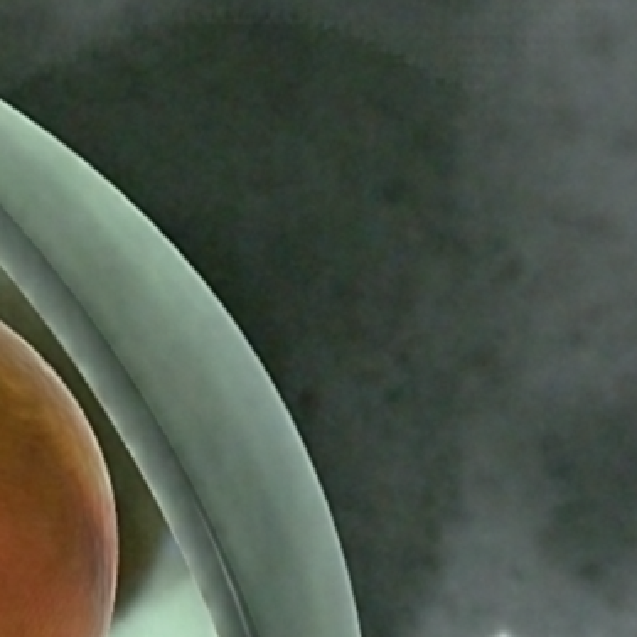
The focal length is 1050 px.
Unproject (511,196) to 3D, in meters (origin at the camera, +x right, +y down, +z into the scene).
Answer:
(0.020, -0.013, 0.109)

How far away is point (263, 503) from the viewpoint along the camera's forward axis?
0.070 meters

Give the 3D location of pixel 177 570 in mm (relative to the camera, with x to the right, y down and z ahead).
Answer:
(-18, 32, 133)

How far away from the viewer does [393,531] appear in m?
0.123

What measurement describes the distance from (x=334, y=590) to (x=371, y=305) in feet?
0.150

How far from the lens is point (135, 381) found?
0.063 m

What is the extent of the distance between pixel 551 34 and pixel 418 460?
49mm

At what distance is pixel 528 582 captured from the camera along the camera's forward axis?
0.117 m

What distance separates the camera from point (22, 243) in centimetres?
6.4

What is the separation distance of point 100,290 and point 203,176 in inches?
2.35

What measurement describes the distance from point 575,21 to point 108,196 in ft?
0.166

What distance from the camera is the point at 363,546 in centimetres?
12.5

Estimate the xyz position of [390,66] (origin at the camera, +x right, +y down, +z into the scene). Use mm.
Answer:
(8, -27, 112)

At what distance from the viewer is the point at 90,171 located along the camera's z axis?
0.085 metres

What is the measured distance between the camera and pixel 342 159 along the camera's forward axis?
0.380 feet

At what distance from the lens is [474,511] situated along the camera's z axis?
0.118 m
